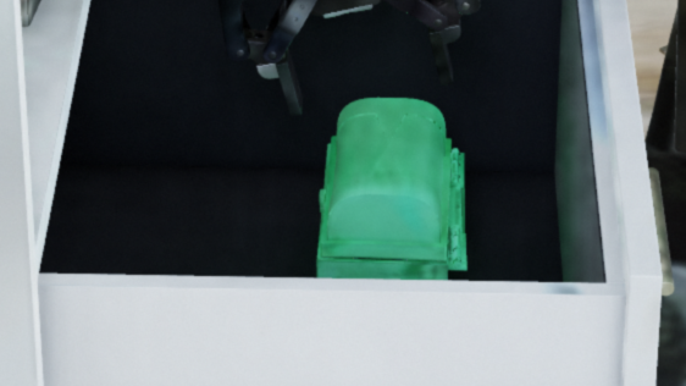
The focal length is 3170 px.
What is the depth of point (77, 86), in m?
2.071
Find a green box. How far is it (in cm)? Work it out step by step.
Position in the image: (391, 156)
Edge pixels: (323, 187), (464, 190)
Size in pixels = sqrt((464 - 323)^2 + (190 - 187)^2) = 141 px
Actual size: about 8.9 cm
Distance from the camera = focal length * actual size / size in pixels = 3170 * 8.9 / 141 = 200.1 cm
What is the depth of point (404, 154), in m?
1.907
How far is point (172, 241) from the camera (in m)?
2.011
